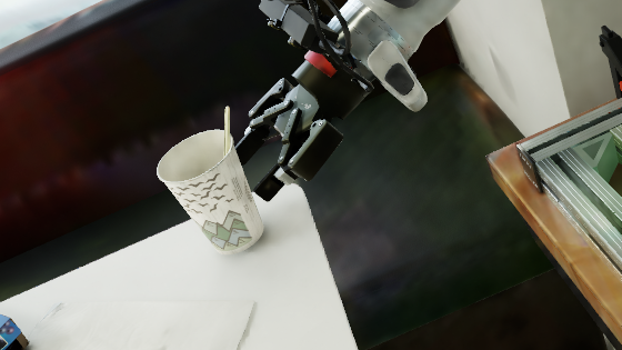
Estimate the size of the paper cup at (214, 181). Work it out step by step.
Actual span ~ 13.3 cm
Endpoints: (182, 141), (259, 237)
Apparent span = sqrt((259 - 182)**2 + (237 - 141)**2) = 123 px
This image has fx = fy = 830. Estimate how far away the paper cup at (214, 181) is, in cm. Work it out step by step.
Depth = focal length * actual span / apparent span = 830 * 13.3 / 123 = 89.7 cm
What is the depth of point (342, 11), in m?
0.851
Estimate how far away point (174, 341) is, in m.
0.814
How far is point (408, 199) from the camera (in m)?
1.266
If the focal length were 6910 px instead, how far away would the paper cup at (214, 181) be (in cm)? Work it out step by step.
Depth = focal length * actual span / apparent span = 6910 * 13.3 / 123 = 747.2 cm
